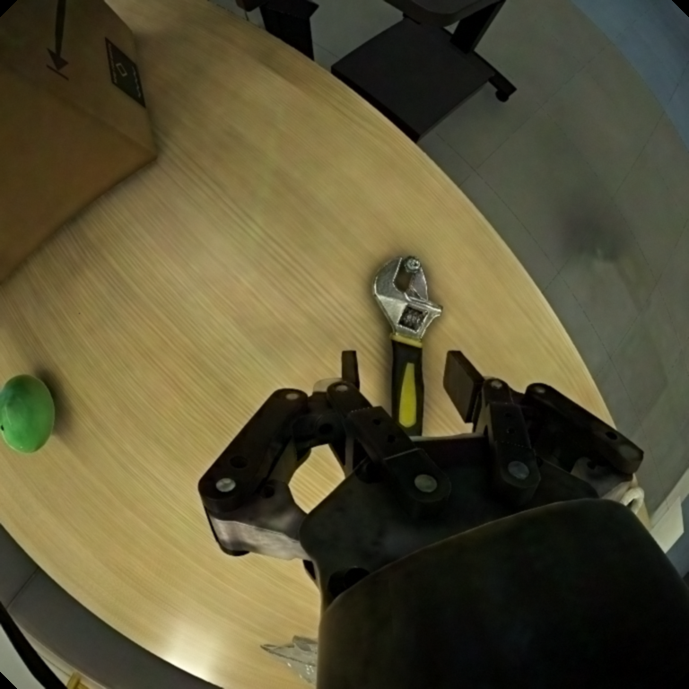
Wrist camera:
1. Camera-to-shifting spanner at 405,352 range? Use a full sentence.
The shifting spanner at 405,352 is at a depth of 24.8 cm.
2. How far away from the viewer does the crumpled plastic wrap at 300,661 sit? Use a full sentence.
The distance from the camera to the crumpled plastic wrap at 300,661 is 32.9 cm.
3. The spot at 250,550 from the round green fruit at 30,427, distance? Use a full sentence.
The estimated distance from the round green fruit at 30,427 to the spot at 250,550 is 32.0 cm.
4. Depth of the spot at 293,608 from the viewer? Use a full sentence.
The spot at 293,608 is at a depth of 32.7 cm.
